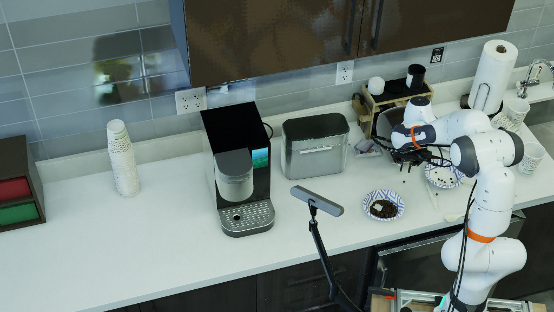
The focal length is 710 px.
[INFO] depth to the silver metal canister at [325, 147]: 8.7 ft.
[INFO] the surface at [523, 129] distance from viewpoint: 9.7 ft.
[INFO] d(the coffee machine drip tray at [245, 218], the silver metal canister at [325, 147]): 1.3 ft.
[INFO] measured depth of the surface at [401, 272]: 8.9 ft.
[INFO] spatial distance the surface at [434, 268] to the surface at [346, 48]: 3.4 ft.
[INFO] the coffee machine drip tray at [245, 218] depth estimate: 8.4 ft.
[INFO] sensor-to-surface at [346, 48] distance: 7.3 ft.
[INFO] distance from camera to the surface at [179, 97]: 8.6 ft.
